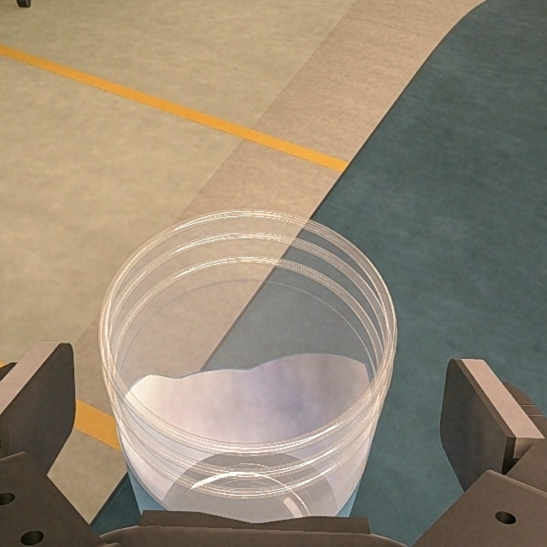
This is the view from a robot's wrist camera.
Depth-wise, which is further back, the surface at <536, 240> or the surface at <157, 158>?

The surface at <157, 158>, by depth.

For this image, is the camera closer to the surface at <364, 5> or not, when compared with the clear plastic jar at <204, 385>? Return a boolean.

false

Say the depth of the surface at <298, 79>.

Roughly 65.0 inches.

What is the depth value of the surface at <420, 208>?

The surface at <420, 208> sits about 11.6 inches away.

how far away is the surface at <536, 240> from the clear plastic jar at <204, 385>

Roughly 7.1 inches.

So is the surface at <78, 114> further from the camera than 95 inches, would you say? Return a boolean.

false

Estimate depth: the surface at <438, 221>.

Roughly 11.4 inches from the viewpoint.

